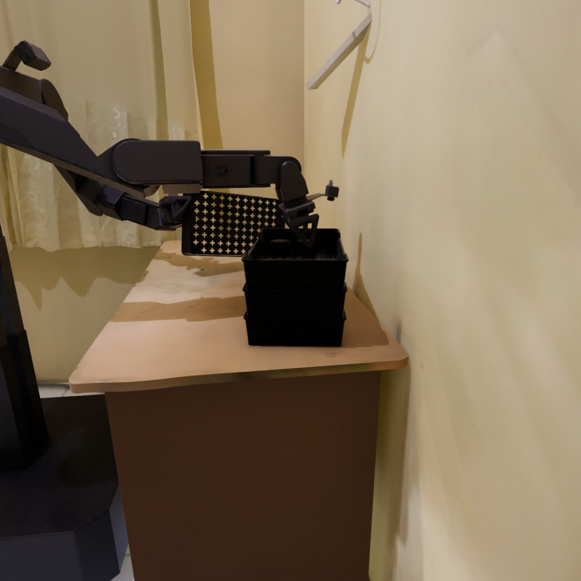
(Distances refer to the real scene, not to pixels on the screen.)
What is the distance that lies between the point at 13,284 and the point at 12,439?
0.411 metres

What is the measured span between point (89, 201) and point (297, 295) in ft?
3.204

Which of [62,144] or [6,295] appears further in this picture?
[6,295]

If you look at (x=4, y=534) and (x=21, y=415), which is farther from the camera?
(x=21, y=415)

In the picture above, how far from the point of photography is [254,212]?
1.343 m

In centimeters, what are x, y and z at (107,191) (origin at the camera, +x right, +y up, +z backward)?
(-59.8, 32.5, -143.1)

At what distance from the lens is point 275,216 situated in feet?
4.549

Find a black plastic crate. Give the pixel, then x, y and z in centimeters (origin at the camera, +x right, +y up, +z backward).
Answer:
(188, 225), at (-29.1, 18.6, -125.1)

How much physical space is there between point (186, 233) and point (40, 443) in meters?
0.748

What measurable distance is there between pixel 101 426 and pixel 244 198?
0.840m

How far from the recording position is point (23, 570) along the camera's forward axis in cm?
101.3

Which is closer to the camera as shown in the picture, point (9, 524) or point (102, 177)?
point (102, 177)

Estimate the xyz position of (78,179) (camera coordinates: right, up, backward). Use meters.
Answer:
(-0.664, 0.348, -1.372)

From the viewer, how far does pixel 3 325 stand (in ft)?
3.811

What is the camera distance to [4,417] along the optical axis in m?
1.139

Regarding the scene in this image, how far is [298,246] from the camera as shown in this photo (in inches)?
40.35

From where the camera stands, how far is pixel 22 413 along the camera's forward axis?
1.181m

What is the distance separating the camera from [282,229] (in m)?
1.083
